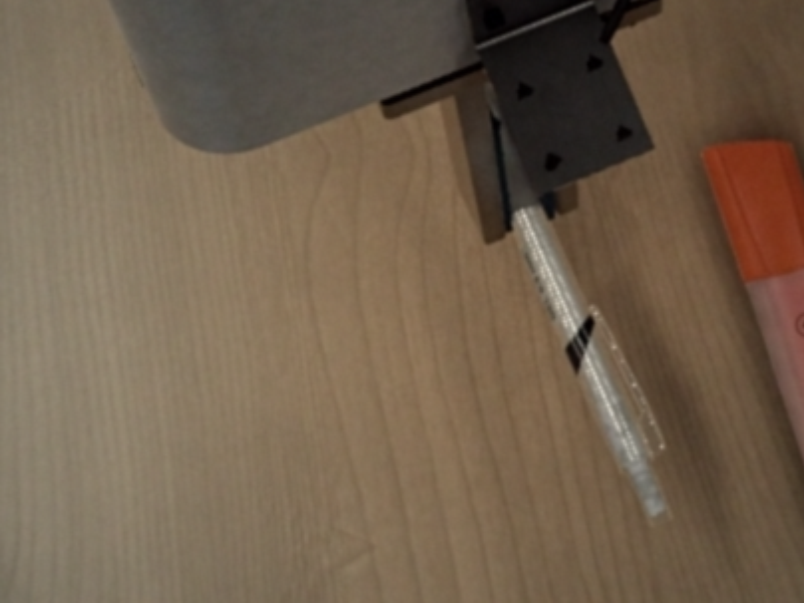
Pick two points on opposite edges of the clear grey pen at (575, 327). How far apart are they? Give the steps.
Actual span ≈ 1.2 cm
Edges: (559, 335), (600, 316)
Span in pixels = √((600 − 559)² + (335 − 316)²) = 45 px
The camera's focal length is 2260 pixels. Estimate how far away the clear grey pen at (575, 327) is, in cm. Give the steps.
Depth = focal length × actual span ÷ span in pixels = 2260 × 1.2 ÷ 45 = 60.3 cm
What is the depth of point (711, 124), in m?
0.654
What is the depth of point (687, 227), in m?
0.647
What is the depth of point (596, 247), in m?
0.647
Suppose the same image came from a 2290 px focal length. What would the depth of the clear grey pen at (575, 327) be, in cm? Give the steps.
Depth = focal length × actual span ÷ span in pixels = 2290 × 1.2 ÷ 45 = 61.1 cm
